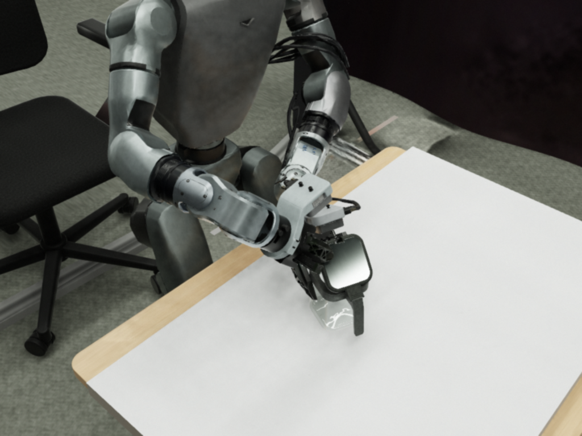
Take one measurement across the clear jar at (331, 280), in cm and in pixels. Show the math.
True size ≈ 8.4 cm
Endpoints: (310, 278), (368, 286)
Size in the image = sqrt((368 - 310)^2 + (286 - 278)^2) = 59 px
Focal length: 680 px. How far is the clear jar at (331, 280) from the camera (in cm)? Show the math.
Depth = focal length * true size / size in the image = 680 * 8.4 / 59 = 96.8 cm
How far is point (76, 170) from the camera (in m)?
1.68
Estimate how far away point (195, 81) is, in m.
1.02
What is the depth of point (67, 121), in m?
1.86
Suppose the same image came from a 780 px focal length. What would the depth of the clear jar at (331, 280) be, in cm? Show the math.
Depth = focal length * true size / size in the image = 780 * 8.4 / 59 = 111.1 cm
